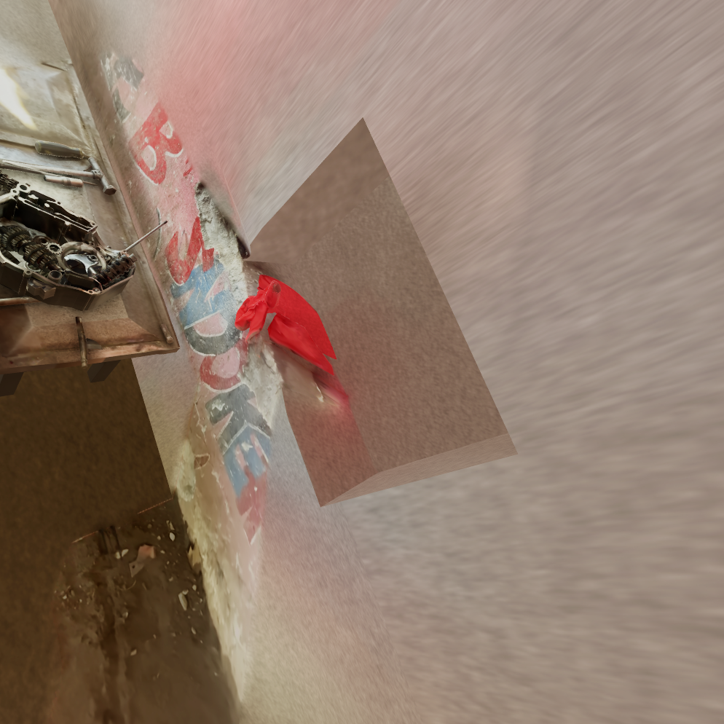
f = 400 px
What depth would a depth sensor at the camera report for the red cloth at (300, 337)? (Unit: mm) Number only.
1125
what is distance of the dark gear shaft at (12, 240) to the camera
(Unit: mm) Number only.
872
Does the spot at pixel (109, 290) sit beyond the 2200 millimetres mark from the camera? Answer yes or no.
No
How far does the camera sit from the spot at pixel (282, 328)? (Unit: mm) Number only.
1102
